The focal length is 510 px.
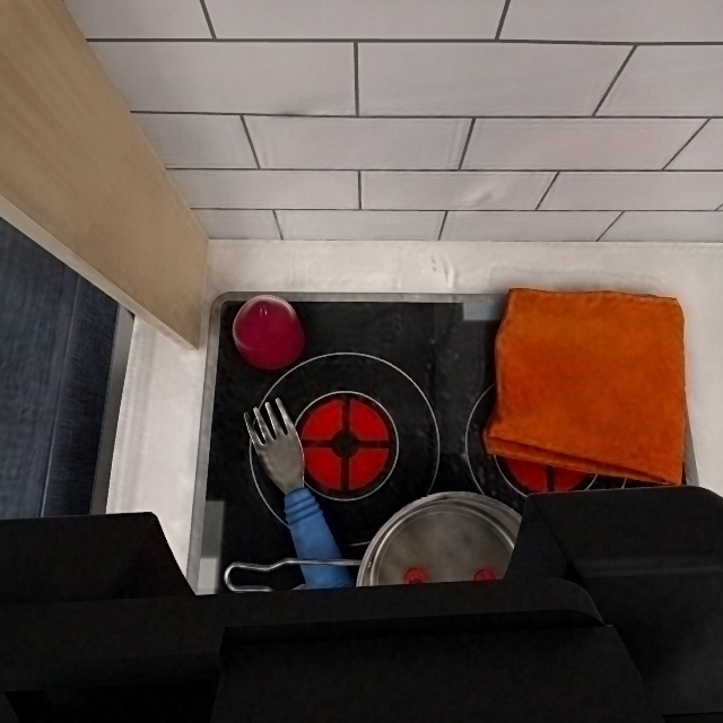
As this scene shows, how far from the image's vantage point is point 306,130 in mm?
225

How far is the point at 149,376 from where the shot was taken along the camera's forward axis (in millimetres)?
303

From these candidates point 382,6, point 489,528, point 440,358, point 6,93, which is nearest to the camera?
point 6,93

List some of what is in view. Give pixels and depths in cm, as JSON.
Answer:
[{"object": "blue handled fork", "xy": [280, 460], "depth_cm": 28.4}, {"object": "orange folded cloth", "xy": [585, 373], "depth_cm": 28.9}]

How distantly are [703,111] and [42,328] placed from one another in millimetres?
397

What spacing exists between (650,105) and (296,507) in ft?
0.799

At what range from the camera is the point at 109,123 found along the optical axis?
7.79 inches

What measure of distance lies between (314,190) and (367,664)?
26.1cm

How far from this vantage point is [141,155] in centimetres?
22.6

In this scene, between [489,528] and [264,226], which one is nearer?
[489,528]

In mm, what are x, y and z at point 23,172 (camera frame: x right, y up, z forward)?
(-101, 56, 152)

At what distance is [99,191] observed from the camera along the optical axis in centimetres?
19.4

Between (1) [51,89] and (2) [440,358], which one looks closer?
(1) [51,89]

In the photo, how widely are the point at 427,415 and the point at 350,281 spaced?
0.095 metres

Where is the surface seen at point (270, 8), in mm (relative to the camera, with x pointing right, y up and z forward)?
(-30, 116, 168)

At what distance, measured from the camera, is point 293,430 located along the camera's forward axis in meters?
0.288

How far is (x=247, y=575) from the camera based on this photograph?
0.892 ft

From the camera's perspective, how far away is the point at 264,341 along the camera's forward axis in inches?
10.53
